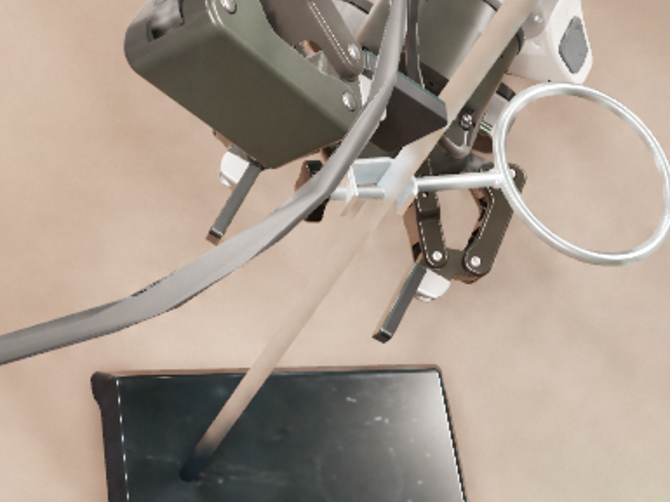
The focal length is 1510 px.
What's the range from the camera to the spot at (101, 121), in mm?
922mm
camera to the spot at (6, 323) distance pls
Measure in mm.
841mm
Depth to the spot at (72, 462), please. Measure in mm.
815mm
If I'm looking through this camera, how far away is the spot at (542, 373), in mm?
935mm
